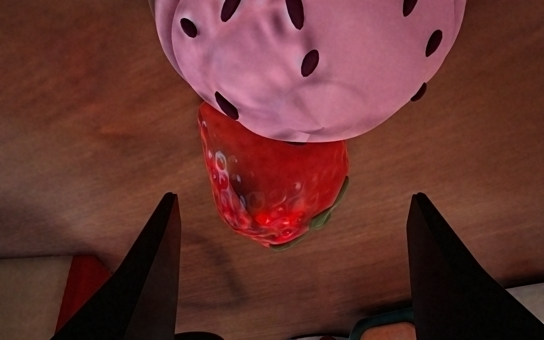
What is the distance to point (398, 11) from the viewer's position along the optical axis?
0.177ft

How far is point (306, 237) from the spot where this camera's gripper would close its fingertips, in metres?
0.09

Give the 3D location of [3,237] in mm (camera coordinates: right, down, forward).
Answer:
(-116, 29, 200)

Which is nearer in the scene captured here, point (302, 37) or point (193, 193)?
point (302, 37)

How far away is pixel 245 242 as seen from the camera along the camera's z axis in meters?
0.21

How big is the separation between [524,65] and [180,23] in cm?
10.1

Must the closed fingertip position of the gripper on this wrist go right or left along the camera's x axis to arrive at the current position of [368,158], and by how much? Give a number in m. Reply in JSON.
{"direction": "right", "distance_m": 0.027}

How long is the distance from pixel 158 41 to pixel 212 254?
0.13m

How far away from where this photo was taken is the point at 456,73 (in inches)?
4.92

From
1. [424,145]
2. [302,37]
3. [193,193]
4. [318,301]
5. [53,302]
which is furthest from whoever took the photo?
[318,301]

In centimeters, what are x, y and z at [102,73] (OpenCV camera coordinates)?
(-4.5, -2.6, 12.2)

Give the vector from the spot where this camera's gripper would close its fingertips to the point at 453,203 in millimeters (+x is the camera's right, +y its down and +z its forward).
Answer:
(67, 3, 62)

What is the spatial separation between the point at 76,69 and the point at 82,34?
0.01m

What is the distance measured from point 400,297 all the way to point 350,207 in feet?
0.39

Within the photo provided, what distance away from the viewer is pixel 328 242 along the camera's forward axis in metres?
0.21

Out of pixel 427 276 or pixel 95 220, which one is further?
pixel 95 220

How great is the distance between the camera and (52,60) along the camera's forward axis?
0.389 feet

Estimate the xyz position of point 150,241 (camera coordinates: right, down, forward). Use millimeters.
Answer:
(-27, 16, 102)

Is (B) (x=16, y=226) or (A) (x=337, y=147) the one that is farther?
(B) (x=16, y=226)

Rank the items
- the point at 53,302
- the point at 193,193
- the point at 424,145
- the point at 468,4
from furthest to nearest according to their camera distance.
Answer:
the point at 53,302 > the point at 193,193 > the point at 424,145 > the point at 468,4

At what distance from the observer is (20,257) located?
21.8cm

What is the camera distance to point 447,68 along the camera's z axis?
0.12 metres

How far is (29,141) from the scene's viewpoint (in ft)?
0.48

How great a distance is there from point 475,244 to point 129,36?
17.9 cm

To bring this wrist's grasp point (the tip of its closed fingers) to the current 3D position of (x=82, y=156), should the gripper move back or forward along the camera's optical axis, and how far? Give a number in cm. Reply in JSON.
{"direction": "forward", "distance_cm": 3.1}

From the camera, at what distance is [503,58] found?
121mm
